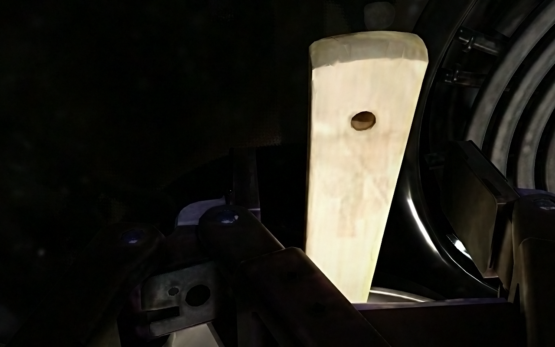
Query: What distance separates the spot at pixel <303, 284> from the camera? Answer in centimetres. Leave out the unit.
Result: 9.4
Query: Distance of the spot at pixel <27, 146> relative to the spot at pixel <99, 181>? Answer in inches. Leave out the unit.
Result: 1.2
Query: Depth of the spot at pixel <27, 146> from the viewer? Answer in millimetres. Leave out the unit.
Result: 240
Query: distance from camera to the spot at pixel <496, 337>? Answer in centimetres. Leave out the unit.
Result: 9.3
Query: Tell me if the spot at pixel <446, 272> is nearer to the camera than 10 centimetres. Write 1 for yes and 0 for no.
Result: 0
